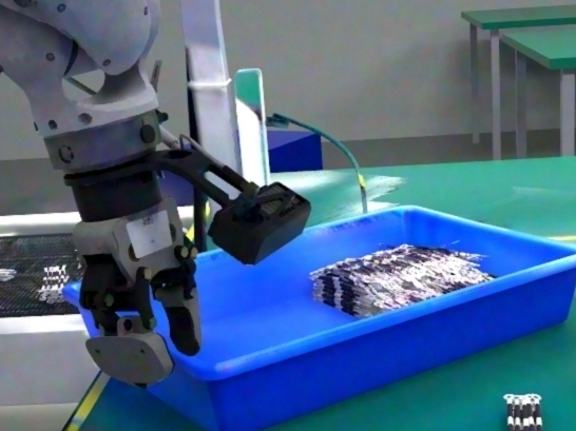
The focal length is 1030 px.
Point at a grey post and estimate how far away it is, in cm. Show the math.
Position in the image: (205, 56)
Opposite edges: (188, 107), (263, 101)
Span in the image = √((263 − 188)² + (107 − 101)²) = 75 px
Real span ≈ 9.2 cm
Distance = focal length × real span / span in the image = 1030 × 9.2 / 75 = 126.3 cm
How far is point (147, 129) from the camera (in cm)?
66.4
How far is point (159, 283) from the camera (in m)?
0.739
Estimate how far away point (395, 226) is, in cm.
119.1
